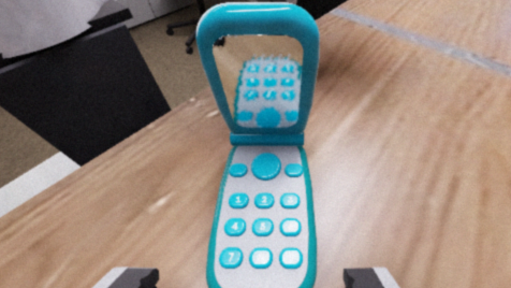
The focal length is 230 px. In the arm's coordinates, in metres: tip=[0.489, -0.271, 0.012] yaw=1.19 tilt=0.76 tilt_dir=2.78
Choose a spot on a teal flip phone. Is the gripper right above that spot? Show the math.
Teal flip phone: at (267, 231)
Spot straight below the gripper: (254, 286)
Error right in the image ≈ 0.005 m
Error up in the image ≈ 0.020 m
Image right, in the arm's axes = (cos(yaw), sin(yaw)) = (cos(1.19), sin(1.19)) = (0.372, 0.928)
Image up, in the arm's axes = (-sin(yaw), cos(yaw)) = (-0.928, 0.372)
Move = error right * image right + error up * image up = 0.005 * (0.372, 0.928) + 0.020 * (-0.928, 0.372) = (-0.017, 0.012) m
Goal = tip + move = (0.489, -0.271) + (-0.017, 0.012) = (0.472, -0.259) m
Length of the move = sqrt((-0.017)^2 + 0.012^2) = 0.021 m
Lined up (within 0.02 m)? 0.021 >= 0.02, so no
